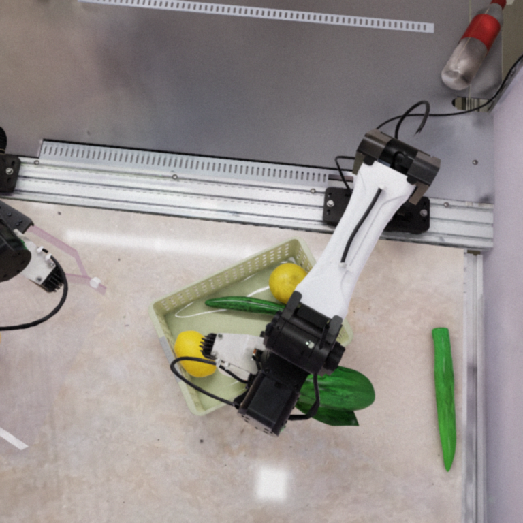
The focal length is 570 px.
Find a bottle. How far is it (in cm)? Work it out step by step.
Pixel: (482, 37)
Endpoints: (462, 35), (489, 50)
Size in the image = √((489 − 462)² + (50 − 35)²) = 31 px
Physical size ≈ 6.1 cm
Depth = focal length × physical size ÷ size in the image = 570 × 6.1 ÷ 31 = 112.2 cm
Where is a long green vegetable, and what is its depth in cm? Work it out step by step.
Pixel: (446, 412)
Endpoints: (440, 326), (450, 467)
Size in the image = √((450 − 440)² + (467 − 326)²) = 141 px
Physical size ≈ 23.5 cm
Depth = focal length × physical size ÷ size in the image = 570 × 23.5 ÷ 141 = 95.0 cm
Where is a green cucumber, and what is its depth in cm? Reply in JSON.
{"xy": [245, 302], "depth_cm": 101.2}
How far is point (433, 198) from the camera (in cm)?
111.4
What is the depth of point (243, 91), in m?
1.18
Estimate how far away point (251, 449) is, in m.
0.97
